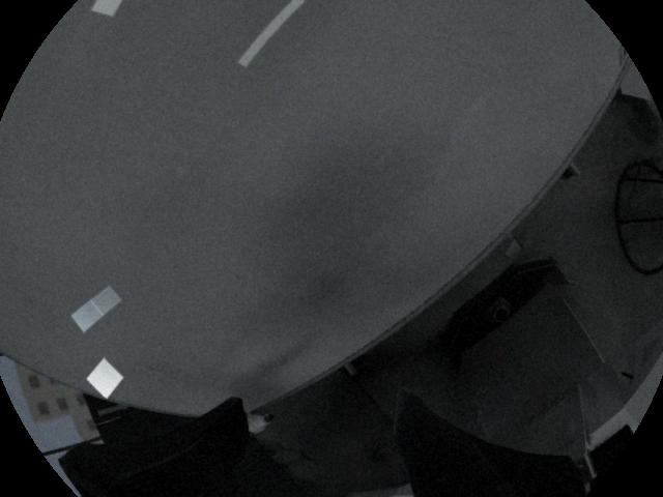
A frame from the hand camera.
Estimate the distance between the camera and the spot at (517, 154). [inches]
6.2 inches.
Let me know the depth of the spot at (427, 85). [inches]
4.3 inches.
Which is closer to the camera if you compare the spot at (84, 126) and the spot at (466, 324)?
The spot at (84, 126).
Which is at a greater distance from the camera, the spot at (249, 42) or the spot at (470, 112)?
The spot at (470, 112).
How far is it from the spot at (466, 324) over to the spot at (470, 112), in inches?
31.7 inches.
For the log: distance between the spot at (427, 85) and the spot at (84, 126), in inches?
7.4 inches.
